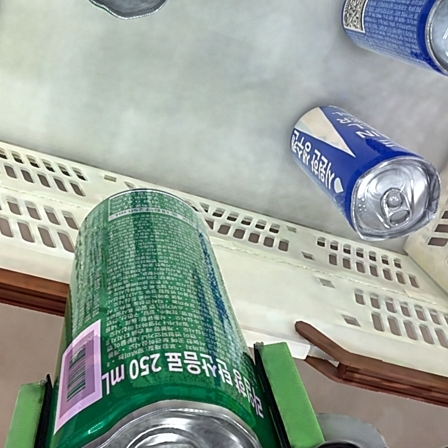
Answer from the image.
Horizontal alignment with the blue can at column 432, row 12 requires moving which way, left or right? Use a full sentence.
Relative to the end effector, the blue can at column 432, row 12 falls on the right.
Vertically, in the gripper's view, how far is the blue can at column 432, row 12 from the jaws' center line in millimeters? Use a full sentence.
In the wrist view, the vertical jog that puts the tool tip in line with the blue can at column 432, row 12 is 82 mm up.
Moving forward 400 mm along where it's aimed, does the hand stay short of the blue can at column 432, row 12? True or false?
false
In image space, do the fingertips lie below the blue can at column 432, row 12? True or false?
True.
